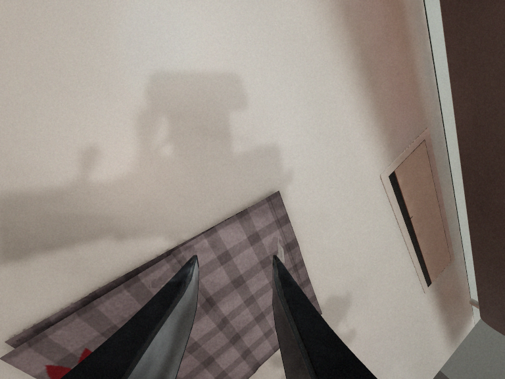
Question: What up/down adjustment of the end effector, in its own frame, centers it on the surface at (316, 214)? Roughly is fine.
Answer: 7 cm down

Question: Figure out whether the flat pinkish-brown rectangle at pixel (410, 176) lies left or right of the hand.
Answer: right

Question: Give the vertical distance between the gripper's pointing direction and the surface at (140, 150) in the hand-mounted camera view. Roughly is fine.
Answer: 4 cm up

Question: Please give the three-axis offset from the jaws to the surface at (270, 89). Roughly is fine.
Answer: 3 cm right, 9 cm up and 15 cm forward

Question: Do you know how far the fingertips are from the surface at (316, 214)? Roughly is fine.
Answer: roughly 19 cm

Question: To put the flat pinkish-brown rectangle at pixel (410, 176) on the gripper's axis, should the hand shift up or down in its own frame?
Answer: down

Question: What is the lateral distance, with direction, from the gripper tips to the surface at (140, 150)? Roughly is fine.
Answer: 9 cm left

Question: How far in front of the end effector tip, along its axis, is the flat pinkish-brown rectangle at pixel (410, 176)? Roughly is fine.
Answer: roughly 22 cm

